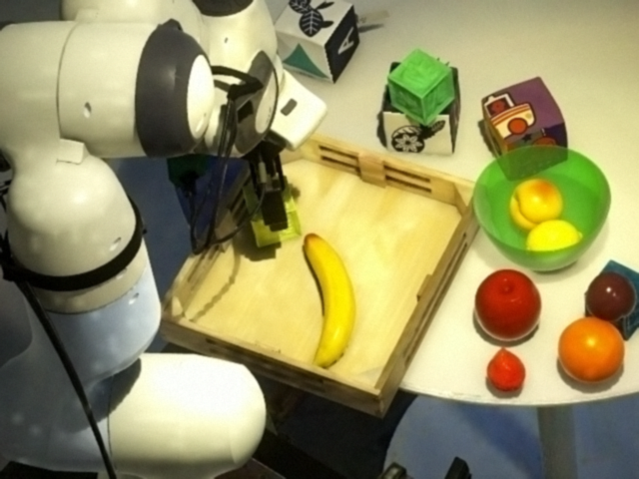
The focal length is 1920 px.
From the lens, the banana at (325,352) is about two hundred thirteen centimetres away.
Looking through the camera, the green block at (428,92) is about two hundred nineteen centimetres away.
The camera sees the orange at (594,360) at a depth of two hundred four centimetres.
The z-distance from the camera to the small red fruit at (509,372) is two hundred seven centimetres.
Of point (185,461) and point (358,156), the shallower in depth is point (185,461).
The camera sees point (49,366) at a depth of one hundred sixty-four centimetres.
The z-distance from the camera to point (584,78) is two hundred thirty-four centimetres.
